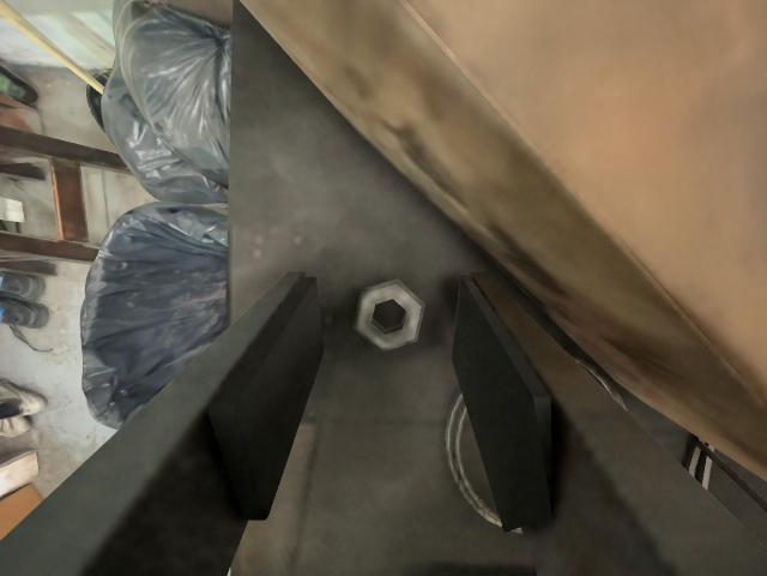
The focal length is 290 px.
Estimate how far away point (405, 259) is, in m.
0.087
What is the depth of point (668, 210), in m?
0.038
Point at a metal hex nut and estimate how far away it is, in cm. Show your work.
Position in the image: (372, 333)
Opposite edges: (360, 290), (416, 340)
Span in pixels = √((416 - 360)² + (340 - 290)²) = 75 px
True span ≈ 2.1 cm
Depth = focal length × true span / span in pixels = 290 × 2.1 / 75 = 8.1 cm
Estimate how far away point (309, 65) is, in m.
0.069
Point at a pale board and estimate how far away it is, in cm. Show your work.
Position in the image: (24, 465)
Opposite edges: (9, 456), (23, 485)
Span in pixels = √((23 - 9)² + (485 - 456)²) = 32 px
True span ≈ 12.3 cm
Depth = focal length × true span / span in pixels = 290 × 12.3 / 32 = 111.5 cm
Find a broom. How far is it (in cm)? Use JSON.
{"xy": [14, 15], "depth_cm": 56.7}
